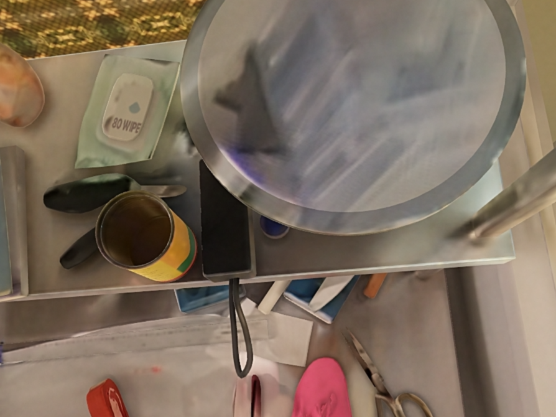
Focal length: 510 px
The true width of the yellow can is 0.071 meters.
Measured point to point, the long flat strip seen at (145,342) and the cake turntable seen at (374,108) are 0.566 meters apart.
